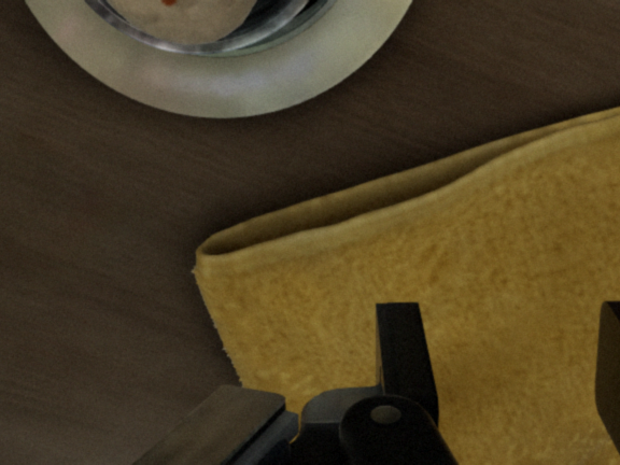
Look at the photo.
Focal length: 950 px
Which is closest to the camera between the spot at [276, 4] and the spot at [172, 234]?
The spot at [276, 4].
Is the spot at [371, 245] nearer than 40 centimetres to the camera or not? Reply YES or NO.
YES.
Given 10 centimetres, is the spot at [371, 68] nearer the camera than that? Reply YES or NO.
NO.
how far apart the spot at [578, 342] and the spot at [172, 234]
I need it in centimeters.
12.8 centimetres.
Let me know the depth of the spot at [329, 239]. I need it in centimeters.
27.9 centimetres.
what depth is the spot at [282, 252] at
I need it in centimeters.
28.0 centimetres.
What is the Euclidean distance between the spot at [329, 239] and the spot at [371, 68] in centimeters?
5.2 centimetres.
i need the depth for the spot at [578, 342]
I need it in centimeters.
27.9 centimetres.
